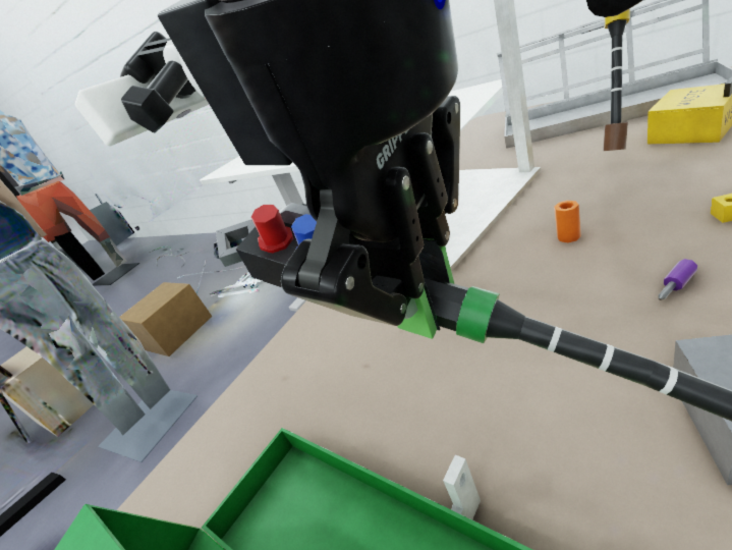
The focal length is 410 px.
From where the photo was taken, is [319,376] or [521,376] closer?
[521,376]

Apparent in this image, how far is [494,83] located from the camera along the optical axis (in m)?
1.577

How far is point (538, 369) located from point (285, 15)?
1.200 ft

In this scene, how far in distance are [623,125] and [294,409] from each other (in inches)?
21.69

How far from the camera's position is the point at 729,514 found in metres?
0.247

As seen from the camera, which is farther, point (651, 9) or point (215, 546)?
point (651, 9)

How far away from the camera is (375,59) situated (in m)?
0.112

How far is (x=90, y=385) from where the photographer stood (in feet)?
5.547

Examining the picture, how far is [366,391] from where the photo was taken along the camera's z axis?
1.413 ft

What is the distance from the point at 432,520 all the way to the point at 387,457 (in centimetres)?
7.1

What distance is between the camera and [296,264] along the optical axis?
14.9 centimetres

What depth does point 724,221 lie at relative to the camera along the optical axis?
0.454 meters

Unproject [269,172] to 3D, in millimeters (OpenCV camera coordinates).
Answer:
(-399, -422, 1684)

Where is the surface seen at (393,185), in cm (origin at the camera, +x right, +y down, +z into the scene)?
(1.1, -3.4, 15.5)

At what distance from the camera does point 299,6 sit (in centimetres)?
10.2

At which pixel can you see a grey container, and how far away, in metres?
[697,75], 0.802 metres

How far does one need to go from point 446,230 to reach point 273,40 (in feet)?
0.430

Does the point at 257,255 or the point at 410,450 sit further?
the point at 410,450

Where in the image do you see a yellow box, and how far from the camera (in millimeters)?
(691,106), 599 millimeters

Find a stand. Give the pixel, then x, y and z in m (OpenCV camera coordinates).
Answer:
[481, 195], at (0.198, -0.137, 0.698)
